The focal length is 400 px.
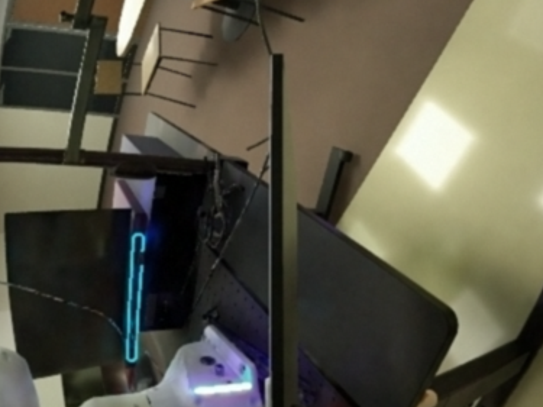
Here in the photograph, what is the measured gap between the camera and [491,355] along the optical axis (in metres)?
0.741

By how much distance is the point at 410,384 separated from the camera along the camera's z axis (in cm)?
33.2

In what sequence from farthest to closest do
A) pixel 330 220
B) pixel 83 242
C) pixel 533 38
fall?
pixel 330 220 → pixel 533 38 → pixel 83 242

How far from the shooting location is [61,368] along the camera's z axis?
2.439 feet

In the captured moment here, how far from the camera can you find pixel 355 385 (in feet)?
1.291

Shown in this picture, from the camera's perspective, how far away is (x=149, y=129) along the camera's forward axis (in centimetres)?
122.8

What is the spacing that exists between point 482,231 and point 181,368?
36.14 inches

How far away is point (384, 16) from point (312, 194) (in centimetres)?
82.1

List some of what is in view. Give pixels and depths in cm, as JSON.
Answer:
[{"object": "board", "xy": [281, 244], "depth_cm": 13.1}]

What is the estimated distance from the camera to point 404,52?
1.337 metres

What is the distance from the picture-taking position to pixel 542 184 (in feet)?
2.901

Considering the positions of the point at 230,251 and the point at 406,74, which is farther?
the point at 406,74

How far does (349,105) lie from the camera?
157.3 cm

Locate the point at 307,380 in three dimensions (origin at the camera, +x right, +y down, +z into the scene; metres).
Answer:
(0.043, 0.214, 0.448)

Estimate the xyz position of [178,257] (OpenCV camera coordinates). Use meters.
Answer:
(-0.191, 0.108, 0.800)

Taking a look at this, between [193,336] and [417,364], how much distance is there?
21.51 inches

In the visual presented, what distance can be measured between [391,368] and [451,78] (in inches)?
43.08

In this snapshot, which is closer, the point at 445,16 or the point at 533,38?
the point at 533,38
